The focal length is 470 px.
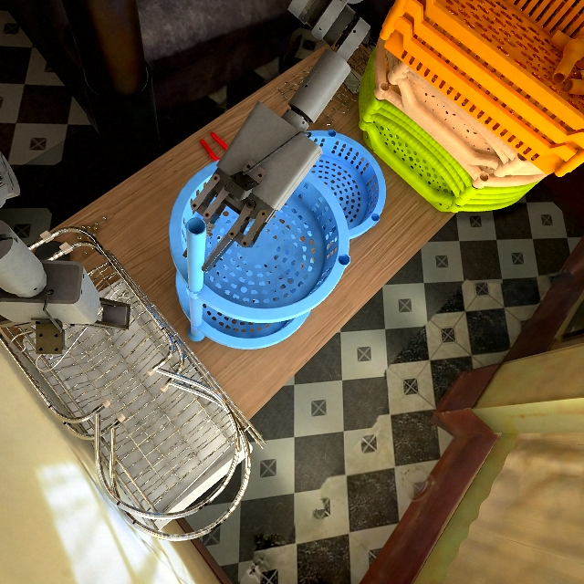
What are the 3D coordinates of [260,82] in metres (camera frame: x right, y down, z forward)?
(-0.138, -0.919, 2.047)

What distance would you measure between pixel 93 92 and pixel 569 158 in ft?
3.227

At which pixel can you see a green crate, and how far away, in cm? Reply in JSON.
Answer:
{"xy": [426, 153], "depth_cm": 108.5}

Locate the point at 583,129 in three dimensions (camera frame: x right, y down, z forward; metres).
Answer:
(0.501, -0.280, 0.801)

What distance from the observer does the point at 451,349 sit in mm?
1906

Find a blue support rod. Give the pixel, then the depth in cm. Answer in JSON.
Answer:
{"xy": [195, 259], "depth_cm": 57.4}

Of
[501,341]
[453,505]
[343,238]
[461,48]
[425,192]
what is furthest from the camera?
[501,341]

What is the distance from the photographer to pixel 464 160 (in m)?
1.020

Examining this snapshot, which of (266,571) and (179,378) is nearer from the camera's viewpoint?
(179,378)

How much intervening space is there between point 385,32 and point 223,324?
66.5cm

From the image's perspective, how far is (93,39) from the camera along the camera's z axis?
2.923ft

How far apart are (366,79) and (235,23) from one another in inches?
25.21

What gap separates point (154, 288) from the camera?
40.29 inches

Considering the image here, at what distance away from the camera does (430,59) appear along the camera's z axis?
86.0 cm

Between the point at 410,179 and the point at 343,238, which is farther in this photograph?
the point at 410,179

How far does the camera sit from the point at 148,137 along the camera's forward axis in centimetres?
120.8

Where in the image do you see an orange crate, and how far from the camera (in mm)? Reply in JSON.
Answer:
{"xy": [433, 15], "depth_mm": 801}

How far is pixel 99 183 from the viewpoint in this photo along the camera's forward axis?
5.162ft

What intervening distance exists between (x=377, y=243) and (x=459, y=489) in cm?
88.2

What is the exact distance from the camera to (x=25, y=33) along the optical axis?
1.901 m
